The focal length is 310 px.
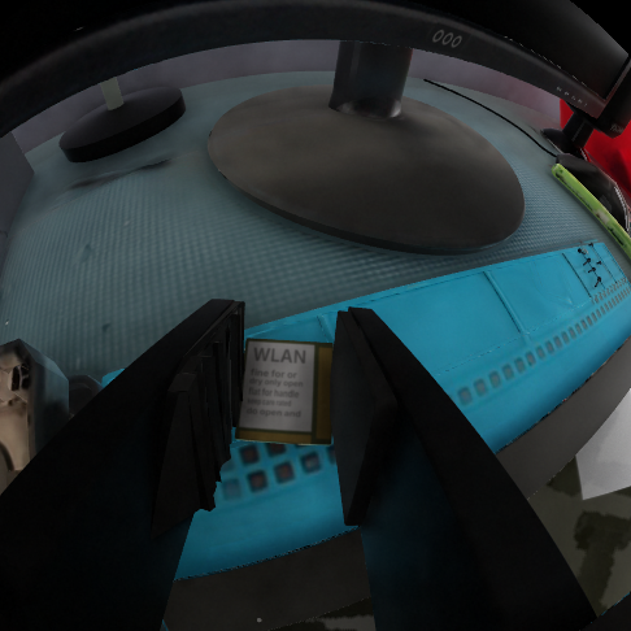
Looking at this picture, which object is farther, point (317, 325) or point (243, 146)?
point (243, 146)

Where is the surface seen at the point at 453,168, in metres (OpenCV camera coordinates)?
(0.084, -0.092, 0.160)

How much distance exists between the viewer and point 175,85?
248 mm

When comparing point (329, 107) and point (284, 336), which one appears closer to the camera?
point (284, 336)

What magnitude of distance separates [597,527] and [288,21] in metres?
0.247

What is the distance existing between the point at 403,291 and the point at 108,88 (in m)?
0.280

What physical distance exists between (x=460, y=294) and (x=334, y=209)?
6.8cm

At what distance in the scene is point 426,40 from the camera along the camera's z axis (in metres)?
0.103

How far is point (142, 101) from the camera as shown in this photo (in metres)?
0.191

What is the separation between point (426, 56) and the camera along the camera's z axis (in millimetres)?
299

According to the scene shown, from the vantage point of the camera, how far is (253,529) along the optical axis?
77 mm

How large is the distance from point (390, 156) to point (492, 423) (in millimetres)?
144

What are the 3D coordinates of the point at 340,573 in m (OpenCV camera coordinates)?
(0.008, 0.072, 0.064)

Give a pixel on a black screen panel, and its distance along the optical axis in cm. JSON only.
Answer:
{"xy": [342, 561], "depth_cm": 6.6}

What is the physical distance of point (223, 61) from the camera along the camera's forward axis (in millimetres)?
247

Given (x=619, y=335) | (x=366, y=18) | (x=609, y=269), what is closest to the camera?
(x=366, y=18)

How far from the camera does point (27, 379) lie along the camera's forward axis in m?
0.063

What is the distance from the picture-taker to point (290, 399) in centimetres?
8.1
